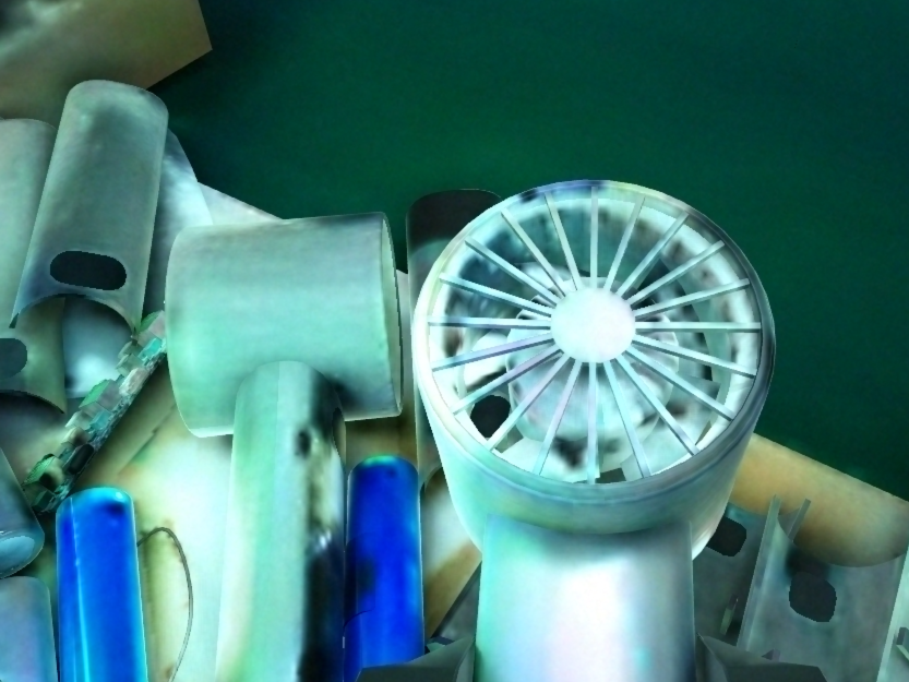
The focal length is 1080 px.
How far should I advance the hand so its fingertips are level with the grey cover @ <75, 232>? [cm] Approximately 13.4 cm.
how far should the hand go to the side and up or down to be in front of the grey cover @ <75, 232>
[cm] Left 14.3 cm / up 7.3 cm.
